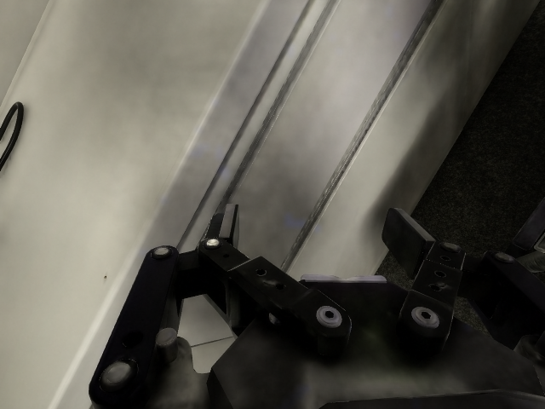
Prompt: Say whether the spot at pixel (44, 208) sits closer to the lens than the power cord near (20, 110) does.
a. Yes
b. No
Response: a. Yes

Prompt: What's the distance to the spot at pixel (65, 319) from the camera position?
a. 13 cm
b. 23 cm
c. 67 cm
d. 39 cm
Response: b. 23 cm

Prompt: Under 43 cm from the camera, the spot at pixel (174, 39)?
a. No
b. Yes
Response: b. Yes

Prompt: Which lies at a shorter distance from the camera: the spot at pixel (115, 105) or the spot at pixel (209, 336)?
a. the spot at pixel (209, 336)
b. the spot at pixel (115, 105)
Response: b. the spot at pixel (115, 105)

